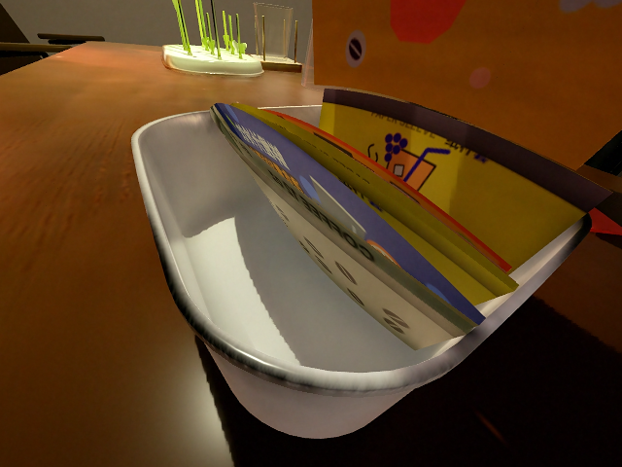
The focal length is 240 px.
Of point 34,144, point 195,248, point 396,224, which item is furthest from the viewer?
point 34,144

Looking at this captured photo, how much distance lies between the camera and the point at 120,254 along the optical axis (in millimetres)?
110

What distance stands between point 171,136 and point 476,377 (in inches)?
5.68

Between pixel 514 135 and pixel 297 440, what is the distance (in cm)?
9.9

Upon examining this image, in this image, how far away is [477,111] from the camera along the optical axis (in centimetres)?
6.7

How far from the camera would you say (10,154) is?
170 millimetres

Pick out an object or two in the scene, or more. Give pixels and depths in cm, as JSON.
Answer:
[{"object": "wooden peg holder", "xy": [284, 67], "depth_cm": 60.6}, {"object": "blue card", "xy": [378, 233], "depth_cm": 5.0}]

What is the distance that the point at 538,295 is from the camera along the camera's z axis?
110mm

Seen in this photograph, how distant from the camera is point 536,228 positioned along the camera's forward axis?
72mm

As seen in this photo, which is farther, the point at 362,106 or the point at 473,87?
the point at 362,106

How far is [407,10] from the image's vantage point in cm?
7.3

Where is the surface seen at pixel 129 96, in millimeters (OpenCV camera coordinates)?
(-223, -169, 307)

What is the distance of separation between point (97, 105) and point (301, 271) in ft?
1.046

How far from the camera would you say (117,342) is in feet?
0.265

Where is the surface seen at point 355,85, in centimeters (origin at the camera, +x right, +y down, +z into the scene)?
(1.9, -6.1, 10.0)

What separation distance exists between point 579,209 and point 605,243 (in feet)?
0.464

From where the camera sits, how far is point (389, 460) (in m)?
0.063

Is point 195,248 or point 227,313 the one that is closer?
point 227,313
